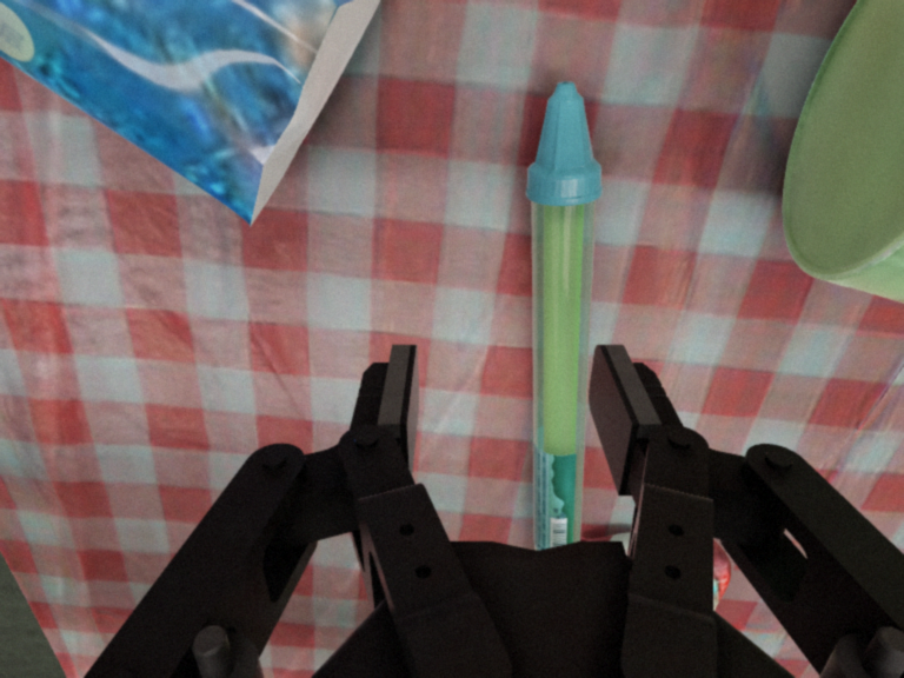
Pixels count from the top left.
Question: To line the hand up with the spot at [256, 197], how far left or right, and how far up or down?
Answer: left 85 millimetres, up 28 millimetres

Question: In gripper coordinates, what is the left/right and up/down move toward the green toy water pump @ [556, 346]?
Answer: right 33 millimetres, down 53 millimetres

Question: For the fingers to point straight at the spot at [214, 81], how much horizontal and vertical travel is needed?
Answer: left 90 millimetres, up 67 millimetres

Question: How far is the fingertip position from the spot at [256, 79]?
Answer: 124 millimetres

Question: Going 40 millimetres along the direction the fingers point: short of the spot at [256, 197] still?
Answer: yes

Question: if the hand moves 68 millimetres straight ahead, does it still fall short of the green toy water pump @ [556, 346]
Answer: yes

